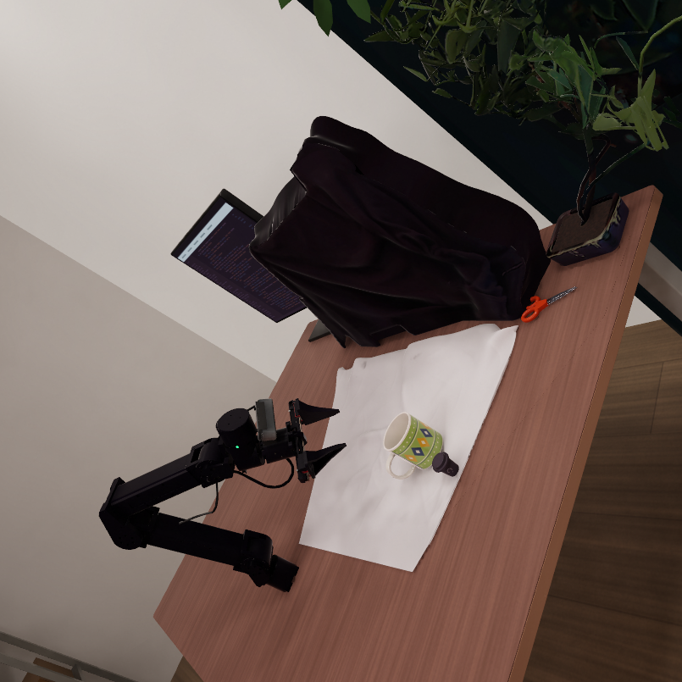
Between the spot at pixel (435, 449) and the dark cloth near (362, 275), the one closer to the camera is the spot at pixel (435, 449).
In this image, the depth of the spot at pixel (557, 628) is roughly sixty-three inches.
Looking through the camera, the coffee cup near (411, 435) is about forty-three inches away.
